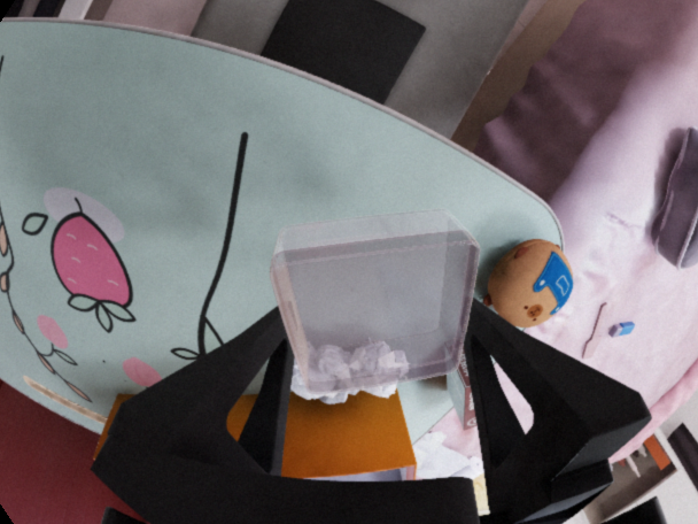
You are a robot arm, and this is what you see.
Of the pair the brown plush capybara at 538,284 and the grey pouch at 697,205, the one farther out is the grey pouch.
Checking the clear plastic case at 408,266 against the point at 395,398, the farther from the camera turns out to be the point at 395,398.
From the viewpoint of this photo, the point at 569,144 is 278 millimetres away.
Relative to the camera, the point at 271,380 sits at a depth of 102 millimetres.
From where the picture was taken, the point at 311,126 is about 124 millimetres away.
A straight line from the grey pouch at 697,205 to the clear plastic case at 408,266 would be 372 millimetres long.
The z-distance from the camera to the point at 311,431 is 180 millimetres.
